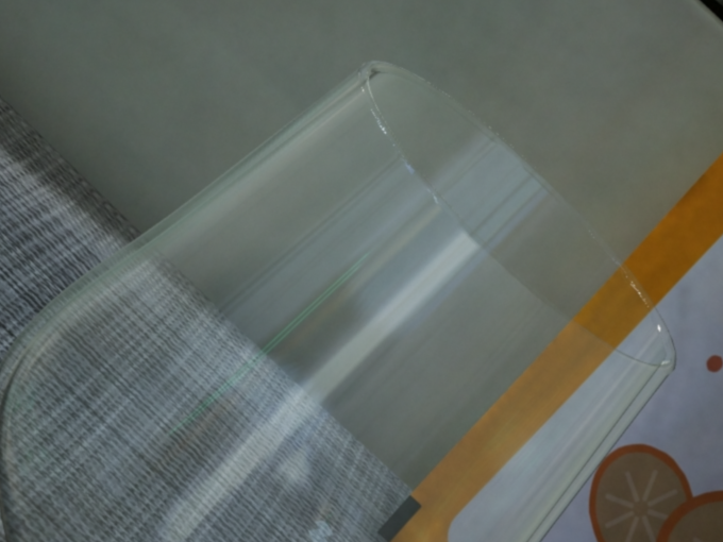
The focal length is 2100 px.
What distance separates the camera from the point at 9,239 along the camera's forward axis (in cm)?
46.8

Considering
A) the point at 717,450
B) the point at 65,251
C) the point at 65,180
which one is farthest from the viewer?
the point at 65,180

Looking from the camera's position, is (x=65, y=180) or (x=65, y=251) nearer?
(x=65, y=251)

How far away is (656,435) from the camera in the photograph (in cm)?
45.8

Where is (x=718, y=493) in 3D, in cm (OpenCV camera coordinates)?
(7.6, 4.8, 45.0)

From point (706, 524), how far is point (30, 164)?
0.18 metres

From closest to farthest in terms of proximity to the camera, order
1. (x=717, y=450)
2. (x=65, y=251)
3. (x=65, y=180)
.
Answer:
(x=717, y=450) → (x=65, y=251) → (x=65, y=180)

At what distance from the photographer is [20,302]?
0.45 metres

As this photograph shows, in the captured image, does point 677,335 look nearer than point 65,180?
Yes

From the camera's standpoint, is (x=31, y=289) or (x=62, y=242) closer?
(x=31, y=289)

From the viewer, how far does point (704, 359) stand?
18.05 inches

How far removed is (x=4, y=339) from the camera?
0.43 metres

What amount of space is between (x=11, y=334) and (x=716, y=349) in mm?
151

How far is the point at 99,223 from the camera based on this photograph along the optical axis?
513 mm

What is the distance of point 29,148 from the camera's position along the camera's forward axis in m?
0.52

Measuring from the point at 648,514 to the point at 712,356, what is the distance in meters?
0.04

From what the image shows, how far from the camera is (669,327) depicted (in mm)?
464

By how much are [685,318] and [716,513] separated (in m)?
0.04

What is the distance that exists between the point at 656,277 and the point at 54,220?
14.1 centimetres

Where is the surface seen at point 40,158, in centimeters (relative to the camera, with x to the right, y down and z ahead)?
(-7.9, -2.8, 51.7)

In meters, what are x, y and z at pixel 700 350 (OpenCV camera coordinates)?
(0.074, 0.017, 0.460)

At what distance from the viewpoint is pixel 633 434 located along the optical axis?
0.46 m
